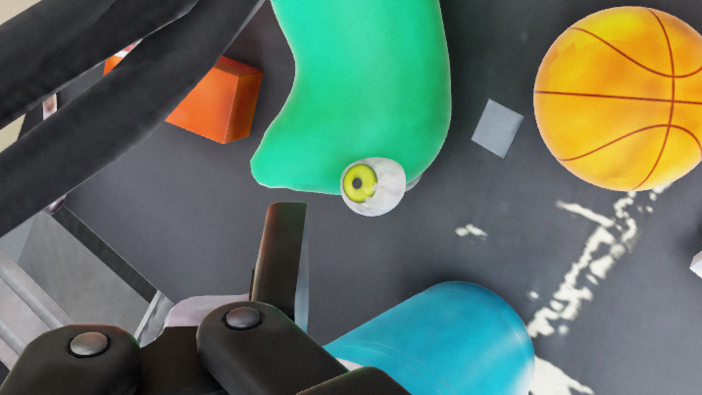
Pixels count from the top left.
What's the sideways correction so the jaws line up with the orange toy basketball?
Centering the tool tip on the orange toy basketball calls for a sideways translation of 5.5 cm to the right.
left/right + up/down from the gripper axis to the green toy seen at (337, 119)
The sideways and vertical offset from the gripper's axis to the green toy seen at (337, 119) is 3.6 cm to the left and 2.8 cm down.
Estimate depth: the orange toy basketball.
Along the camera's viewing axis, the orange toy basketball is 27.3 cm out.
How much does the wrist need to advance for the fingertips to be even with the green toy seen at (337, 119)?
The gripper's remaining advance to be level with the green toy seen at (337, 119) is 15.0 cm.
